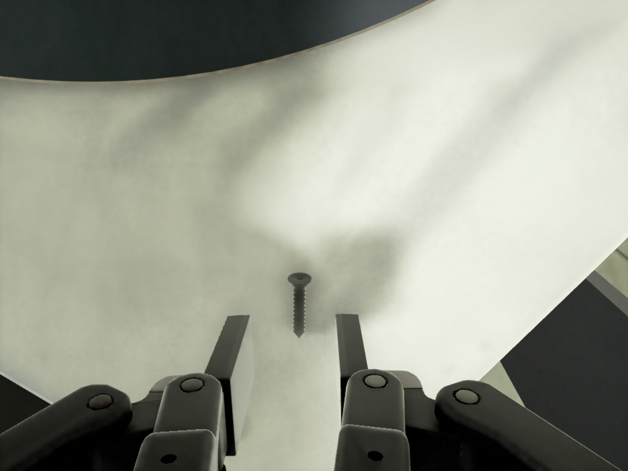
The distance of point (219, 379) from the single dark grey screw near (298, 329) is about 0.062m.
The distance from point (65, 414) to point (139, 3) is 0.103m.
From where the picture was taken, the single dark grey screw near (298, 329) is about 0.186m away.
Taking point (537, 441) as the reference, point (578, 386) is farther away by 0.391m.
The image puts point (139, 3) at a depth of 0.143m.
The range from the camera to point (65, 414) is 0.106m.
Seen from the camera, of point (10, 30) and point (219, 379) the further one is point (10, 30).
